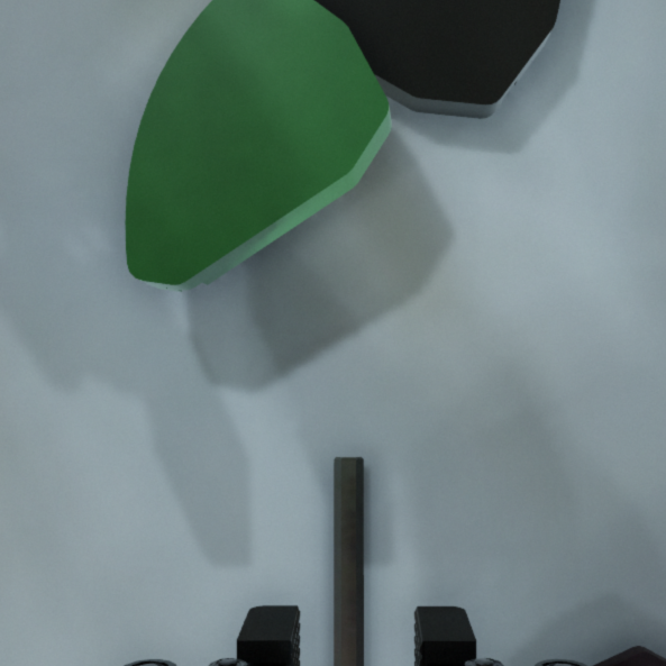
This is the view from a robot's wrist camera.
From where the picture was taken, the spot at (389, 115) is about 6.3 in away.
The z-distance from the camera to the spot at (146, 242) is 6.3 in.
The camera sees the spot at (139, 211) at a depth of 6.3 in.
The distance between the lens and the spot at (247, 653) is 5.6 in.
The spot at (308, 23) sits 6.3 in from the camera.
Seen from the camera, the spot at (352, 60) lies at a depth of 6.3 in.
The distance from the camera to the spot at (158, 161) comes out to 6.3 in.
